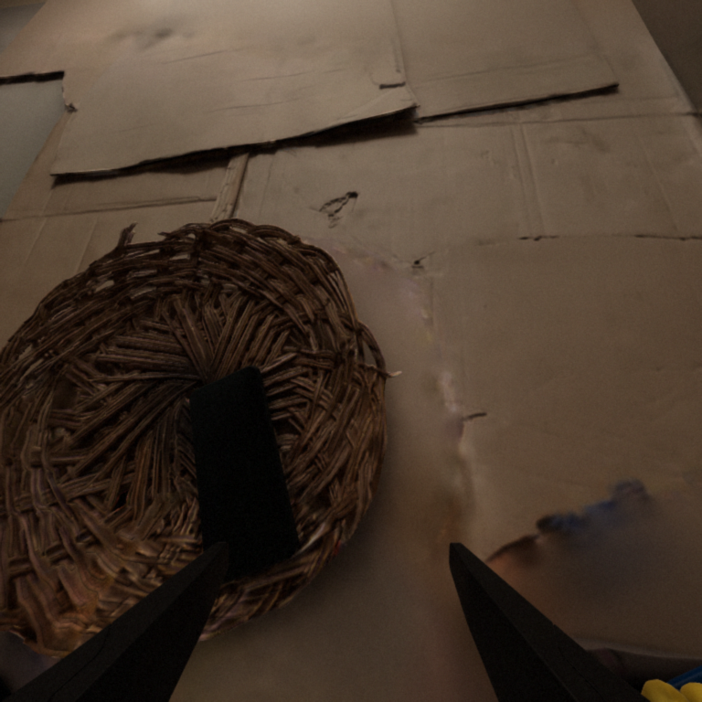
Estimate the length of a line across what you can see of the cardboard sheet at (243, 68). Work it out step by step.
Physical span ≈ 63.0 cm
Edges: (82, 97), (399, 41)
Span in the image = √((399 - 82)² + (97 - 41)²) = 322 px
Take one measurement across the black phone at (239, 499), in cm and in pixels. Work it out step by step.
Physical span ≈ 16.9 cm
Edges: (213, 382), (256, 571)
Span in the image = √((256 - 213)² + (571 - 382)²) = 194 px
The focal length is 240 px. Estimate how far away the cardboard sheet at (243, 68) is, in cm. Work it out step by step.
Depth = focal length × physical span / span in the image = 240 × 63.0 / 322 = 47.0 cm
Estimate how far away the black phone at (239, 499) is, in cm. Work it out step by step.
Depth = focal length × physical span / span in the image = 240 × 16.9 / 194 = 20.9 cm
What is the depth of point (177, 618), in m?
0.068
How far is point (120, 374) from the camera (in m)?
0.280
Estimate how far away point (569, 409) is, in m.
0.237
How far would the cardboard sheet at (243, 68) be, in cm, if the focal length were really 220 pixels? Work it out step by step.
Depth = focal length × physical span / span in the image = 220 × 63.0 / 322 = 43.0 cm
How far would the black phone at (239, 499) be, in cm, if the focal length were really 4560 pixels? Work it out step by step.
Depth = focal length × physical span / span in the image = 4560 × 16.9 / 194 = 397.2 cm
